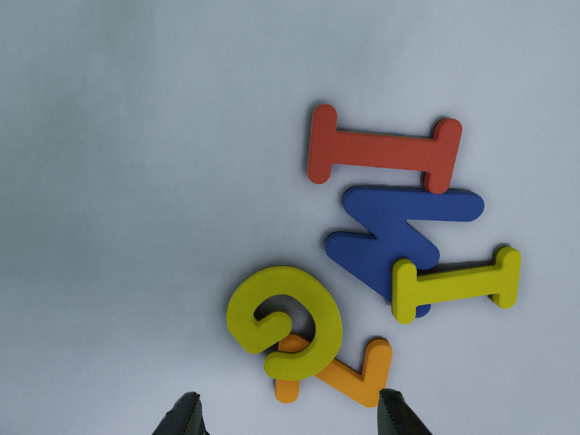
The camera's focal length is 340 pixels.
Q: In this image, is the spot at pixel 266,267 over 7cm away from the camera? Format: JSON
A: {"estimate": true}
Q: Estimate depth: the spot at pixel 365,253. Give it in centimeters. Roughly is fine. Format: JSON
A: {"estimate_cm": 11}
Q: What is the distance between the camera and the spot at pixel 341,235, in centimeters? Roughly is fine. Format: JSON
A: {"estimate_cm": 11}
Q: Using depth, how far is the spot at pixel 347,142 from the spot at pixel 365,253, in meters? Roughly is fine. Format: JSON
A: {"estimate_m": 0.04}
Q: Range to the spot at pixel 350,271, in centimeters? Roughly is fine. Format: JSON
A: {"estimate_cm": 11}
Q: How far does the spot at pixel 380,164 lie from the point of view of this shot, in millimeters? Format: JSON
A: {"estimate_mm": 102}
